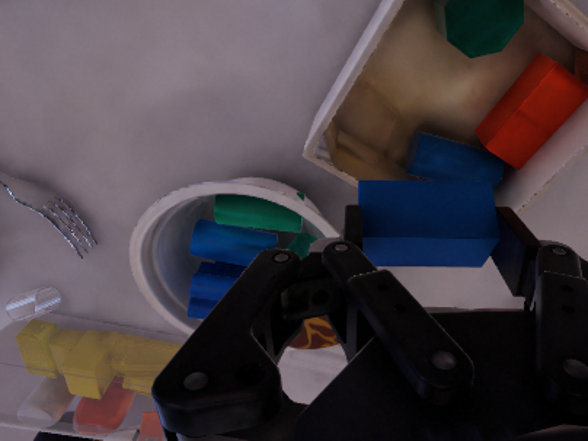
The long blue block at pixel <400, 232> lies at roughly 15 cm from the camera.
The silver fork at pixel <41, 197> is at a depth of 33 cm.
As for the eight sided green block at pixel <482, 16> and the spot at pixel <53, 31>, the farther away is the spot at pixel <53, 31>.
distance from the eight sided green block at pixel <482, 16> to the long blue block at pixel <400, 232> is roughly 12 cm
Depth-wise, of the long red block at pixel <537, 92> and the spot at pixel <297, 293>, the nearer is the spot at pixel <297, 293>.
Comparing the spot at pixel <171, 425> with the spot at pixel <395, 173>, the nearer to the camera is the spot at pixel <171, 425>.
